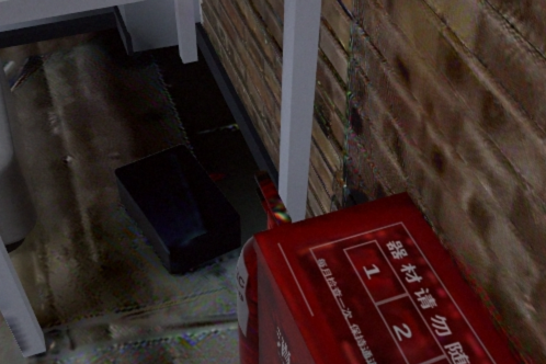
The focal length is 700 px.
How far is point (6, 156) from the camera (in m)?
1.272
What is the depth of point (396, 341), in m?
0.742
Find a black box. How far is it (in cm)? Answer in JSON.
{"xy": [158, 202], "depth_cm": 142.4}
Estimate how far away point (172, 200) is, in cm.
142.9
